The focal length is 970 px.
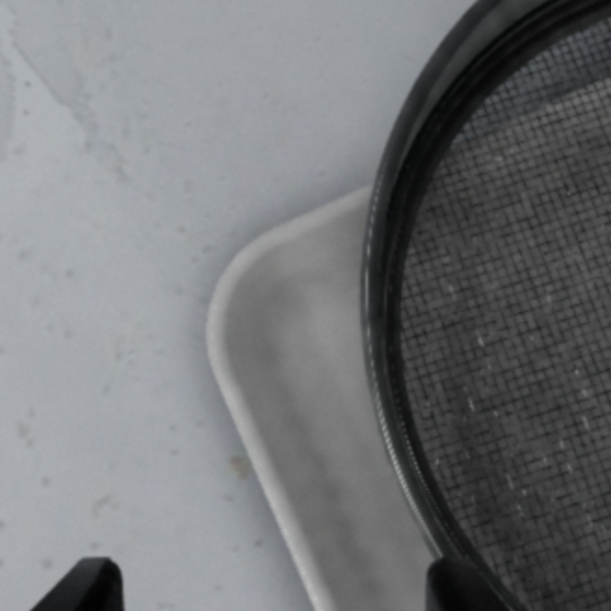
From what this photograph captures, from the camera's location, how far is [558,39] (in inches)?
10.12

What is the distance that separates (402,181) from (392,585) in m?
0.10

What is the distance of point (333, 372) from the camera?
0.26 m

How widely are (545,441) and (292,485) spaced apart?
0.07 meters

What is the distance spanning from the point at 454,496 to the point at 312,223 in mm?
78

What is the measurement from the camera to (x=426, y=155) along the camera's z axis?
0.25m

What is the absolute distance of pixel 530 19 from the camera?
0.25 m

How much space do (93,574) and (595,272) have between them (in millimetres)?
180

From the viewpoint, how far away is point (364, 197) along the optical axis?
0.25 meters

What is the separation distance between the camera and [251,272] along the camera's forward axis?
253 millimetres

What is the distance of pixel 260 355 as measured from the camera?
257 mm

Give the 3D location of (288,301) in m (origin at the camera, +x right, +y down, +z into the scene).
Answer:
(-0.004, -0.001, 0.263)

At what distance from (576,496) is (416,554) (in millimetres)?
43

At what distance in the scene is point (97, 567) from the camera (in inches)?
4.86

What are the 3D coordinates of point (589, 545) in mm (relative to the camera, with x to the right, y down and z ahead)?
(70, 59, 244)

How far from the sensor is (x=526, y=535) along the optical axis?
0.807ft

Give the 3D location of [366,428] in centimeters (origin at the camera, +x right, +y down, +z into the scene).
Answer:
(1.6, 3.2, 25.5)
